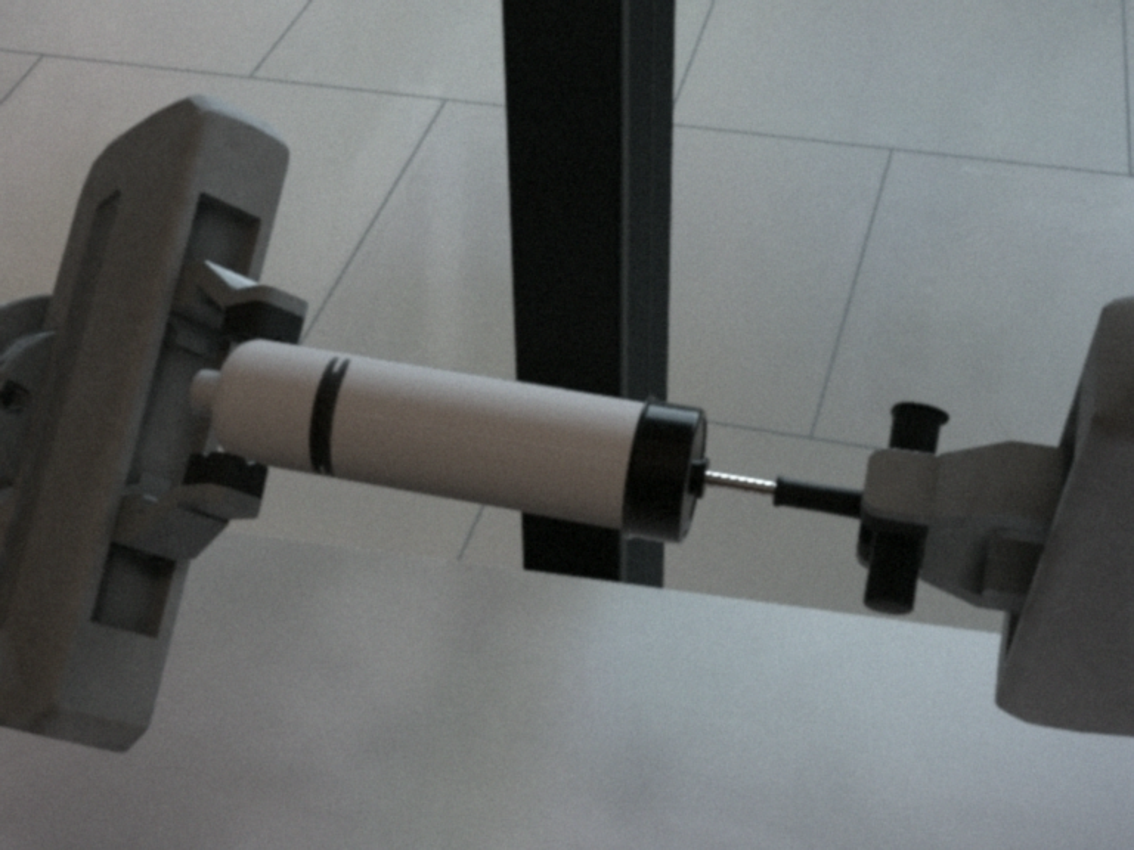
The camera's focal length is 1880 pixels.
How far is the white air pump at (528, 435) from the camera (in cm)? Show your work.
True size ≈ 3.4 cm
Opposite edges: (518, 510), (536, 385)
Size in pixels = √((536 − 518)² + (510 − 385)²) = 126 px
Distance from the camera = focal length × true size ÷ size in pixels = 1880 × 3.4 ÷ 126 = 50.7 cm
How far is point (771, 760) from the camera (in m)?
0.754
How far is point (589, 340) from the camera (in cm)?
90.2
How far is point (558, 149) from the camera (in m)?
0.845
